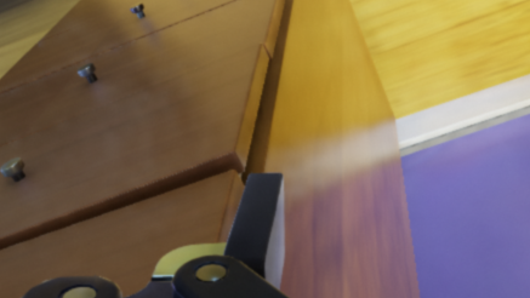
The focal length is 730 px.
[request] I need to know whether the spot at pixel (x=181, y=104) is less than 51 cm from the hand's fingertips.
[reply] Yes.
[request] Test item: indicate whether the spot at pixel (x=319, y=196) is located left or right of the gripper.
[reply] left
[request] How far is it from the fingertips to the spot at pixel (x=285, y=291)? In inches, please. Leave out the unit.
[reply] 9.8
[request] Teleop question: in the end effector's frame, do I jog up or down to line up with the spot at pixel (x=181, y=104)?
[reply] down
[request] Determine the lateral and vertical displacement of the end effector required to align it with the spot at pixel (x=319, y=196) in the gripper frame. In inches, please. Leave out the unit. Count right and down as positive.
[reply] (-2.1, 6.8)
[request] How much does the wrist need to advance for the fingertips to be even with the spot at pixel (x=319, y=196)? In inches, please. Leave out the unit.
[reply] 13.4
